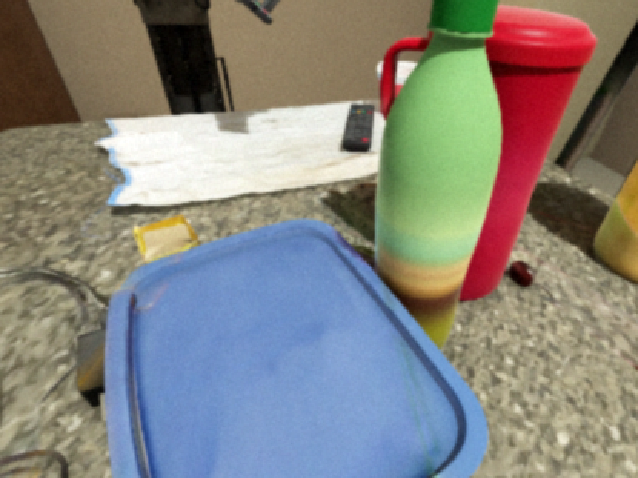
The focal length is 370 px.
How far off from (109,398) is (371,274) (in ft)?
0.499

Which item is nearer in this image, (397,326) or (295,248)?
(397,326)

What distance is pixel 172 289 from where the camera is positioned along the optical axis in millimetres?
262

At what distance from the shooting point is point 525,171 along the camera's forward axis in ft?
0.803

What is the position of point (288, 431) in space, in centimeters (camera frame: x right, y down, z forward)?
(-1.2, 9.2, 18.4)

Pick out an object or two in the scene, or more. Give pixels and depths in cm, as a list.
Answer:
- white cloth (294,134): 62.3 cm
- blue lidded box (295,412): 19.1 cm
- green bottle (440,197): 18.8 cm

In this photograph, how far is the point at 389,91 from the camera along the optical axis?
0.296m

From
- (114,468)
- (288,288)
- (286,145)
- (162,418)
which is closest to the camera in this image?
(114,468)

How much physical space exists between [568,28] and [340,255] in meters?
0.202

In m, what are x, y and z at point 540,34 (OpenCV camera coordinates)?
(0.126, -0.116, 0.190)

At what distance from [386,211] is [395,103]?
2.36 inches

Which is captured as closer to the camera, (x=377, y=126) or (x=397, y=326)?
(x=397, y=326)

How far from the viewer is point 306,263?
0.900 feet

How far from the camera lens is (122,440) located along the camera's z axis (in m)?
0.182

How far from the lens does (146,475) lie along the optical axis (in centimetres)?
17.4

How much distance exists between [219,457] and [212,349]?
5.9cm

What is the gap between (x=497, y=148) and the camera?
0.599ft

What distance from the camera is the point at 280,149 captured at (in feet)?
1.904
